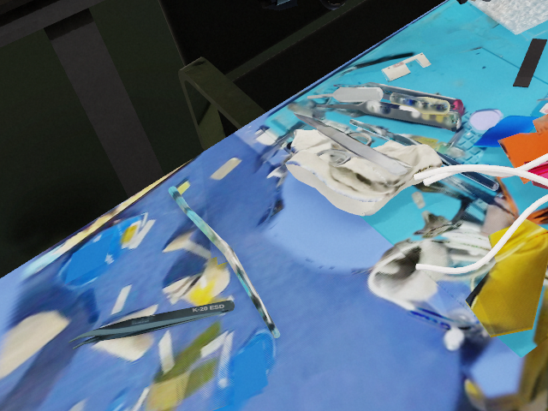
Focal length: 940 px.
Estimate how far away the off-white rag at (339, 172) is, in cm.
69.3
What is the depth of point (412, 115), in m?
0.741
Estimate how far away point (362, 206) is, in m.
0.666
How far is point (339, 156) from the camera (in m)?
0.717
